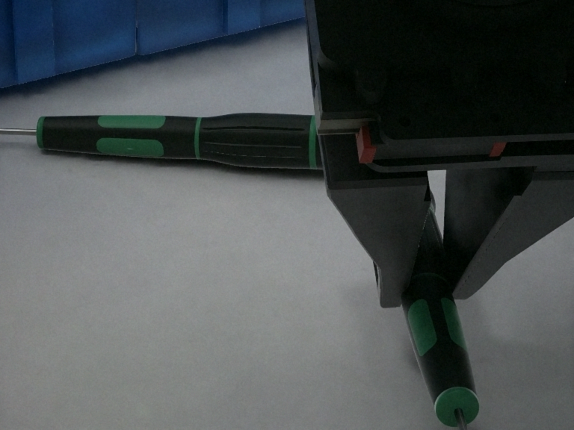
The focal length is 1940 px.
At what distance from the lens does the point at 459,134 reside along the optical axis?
405 mm

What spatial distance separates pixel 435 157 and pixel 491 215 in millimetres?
40

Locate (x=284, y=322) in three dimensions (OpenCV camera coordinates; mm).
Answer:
(-1, 28, 512)

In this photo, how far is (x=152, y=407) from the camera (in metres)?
0.48

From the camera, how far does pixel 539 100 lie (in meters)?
0.41

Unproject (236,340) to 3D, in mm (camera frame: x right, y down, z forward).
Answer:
(-13, 33, 504)

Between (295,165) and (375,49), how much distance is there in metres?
0.18

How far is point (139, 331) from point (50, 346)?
0.94 inches

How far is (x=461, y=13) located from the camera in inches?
15.92

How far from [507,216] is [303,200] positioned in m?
0.13

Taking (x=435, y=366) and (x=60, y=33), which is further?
(x=60, y=33)

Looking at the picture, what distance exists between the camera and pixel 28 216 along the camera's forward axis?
0.56 meters

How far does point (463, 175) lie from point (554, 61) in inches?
2.72

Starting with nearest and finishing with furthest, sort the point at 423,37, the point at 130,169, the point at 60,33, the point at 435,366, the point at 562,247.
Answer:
1. the point at 423,37
2. the point at 435,366
3. the point at 562,247
4. the point at 130,169
5. the point at 60,33

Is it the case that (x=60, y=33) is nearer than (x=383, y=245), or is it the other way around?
(x=383, y=245)

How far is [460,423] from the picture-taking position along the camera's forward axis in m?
0.43

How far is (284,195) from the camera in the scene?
573 millimetres

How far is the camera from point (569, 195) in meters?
0.44

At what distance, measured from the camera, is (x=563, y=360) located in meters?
0.50

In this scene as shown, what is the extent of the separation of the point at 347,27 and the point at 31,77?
0.24 m

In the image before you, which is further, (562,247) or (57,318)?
(562,247)

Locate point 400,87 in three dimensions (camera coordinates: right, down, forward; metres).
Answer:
(0.024, -0.027, 0.409)

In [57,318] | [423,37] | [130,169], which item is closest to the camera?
[423,37]
